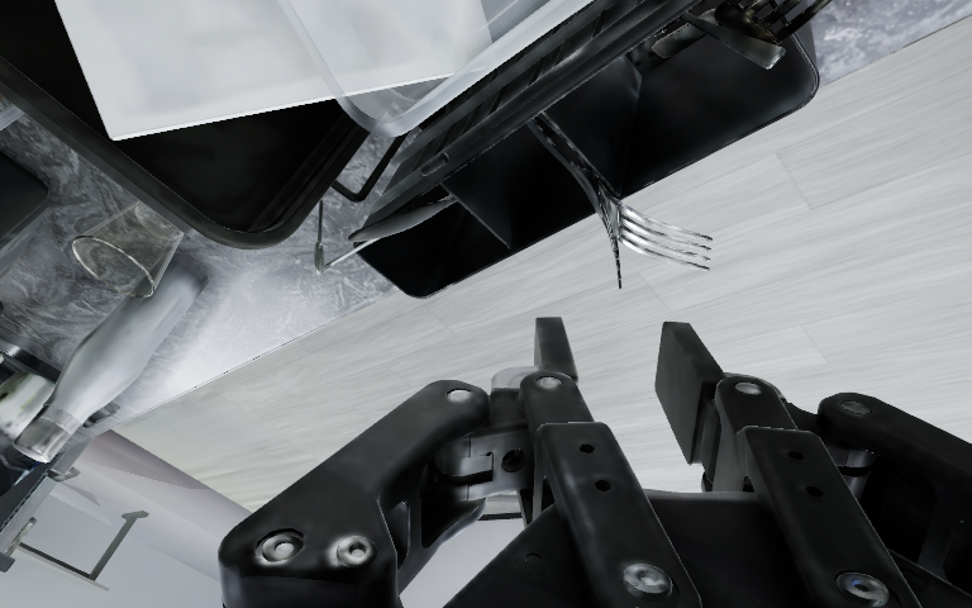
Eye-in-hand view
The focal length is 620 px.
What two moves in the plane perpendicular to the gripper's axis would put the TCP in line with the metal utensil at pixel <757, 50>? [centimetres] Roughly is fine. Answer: The alignment correction needed for the metal utensil at pixel <757, 50> in the gripper's frame is 5cm right and 8cm up.
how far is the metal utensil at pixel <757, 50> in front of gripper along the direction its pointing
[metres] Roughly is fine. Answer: Something like 0.07m.
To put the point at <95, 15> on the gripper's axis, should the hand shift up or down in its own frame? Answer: In the end effector's frame, the vertical direction toward the point at <95, 15> is up.
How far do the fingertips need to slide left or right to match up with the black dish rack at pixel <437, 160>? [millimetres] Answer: Roughly 63mm left for the black dish rack at pixel <437, 160>.
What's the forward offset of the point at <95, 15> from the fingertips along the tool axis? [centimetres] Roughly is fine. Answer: Looks like 9cm.
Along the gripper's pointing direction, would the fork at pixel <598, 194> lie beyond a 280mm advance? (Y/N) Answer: N
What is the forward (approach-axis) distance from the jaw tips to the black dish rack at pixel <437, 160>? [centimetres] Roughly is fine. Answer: 15cm in the pointing direction.
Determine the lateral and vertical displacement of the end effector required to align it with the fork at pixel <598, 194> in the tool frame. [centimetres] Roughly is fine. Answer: Aligning the claw with the fork at pixel <598, 194> in the tool frame takes 1cm right and 2cm up.
